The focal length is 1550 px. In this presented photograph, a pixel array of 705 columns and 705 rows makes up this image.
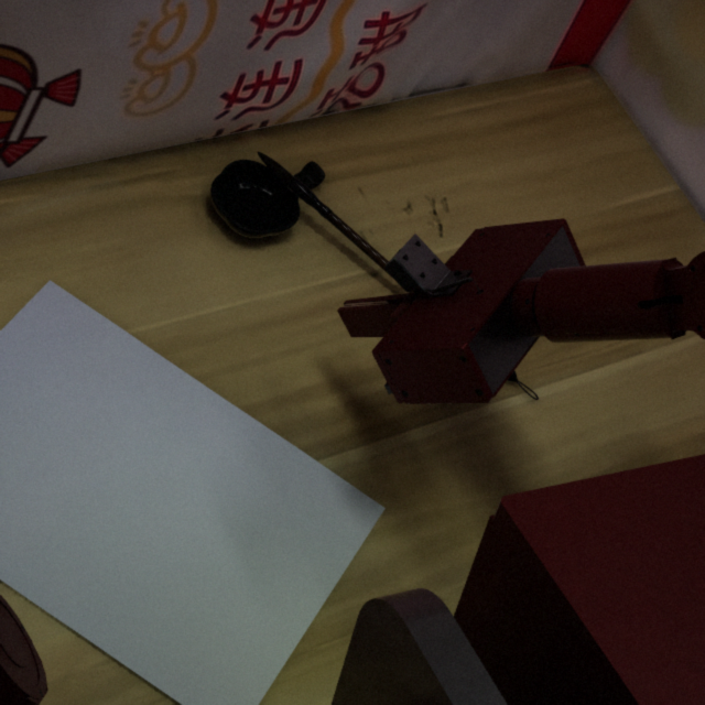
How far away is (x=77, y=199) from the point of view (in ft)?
3.78

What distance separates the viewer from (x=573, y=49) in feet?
4.54

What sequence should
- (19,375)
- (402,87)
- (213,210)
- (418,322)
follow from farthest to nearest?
(402,87) > (213,210) > (19,375) > (418,322)

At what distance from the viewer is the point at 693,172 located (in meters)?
1.36

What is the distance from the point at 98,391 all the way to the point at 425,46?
403mm

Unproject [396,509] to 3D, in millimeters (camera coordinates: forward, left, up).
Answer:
(1092, -31, -111)

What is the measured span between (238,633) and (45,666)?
0.411 ft

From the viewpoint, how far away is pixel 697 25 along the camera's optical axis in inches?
51.79

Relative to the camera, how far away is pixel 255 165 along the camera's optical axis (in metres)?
1.20

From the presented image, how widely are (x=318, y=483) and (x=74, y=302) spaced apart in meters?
0.22

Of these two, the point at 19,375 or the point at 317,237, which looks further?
the point at 317,237

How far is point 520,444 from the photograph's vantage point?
1158 millimetres

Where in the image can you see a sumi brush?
[318, 206]

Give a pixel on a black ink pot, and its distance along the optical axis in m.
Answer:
(252, 191), 1.202 m

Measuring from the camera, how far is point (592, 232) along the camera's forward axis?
1302 millimetres

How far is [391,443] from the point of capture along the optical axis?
3.681ft

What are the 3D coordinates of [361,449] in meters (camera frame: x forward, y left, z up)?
(1.111, -0.007, -0.070)

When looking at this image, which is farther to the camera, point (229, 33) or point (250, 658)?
point (229, 33)

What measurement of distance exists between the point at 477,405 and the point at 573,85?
379 millimetres
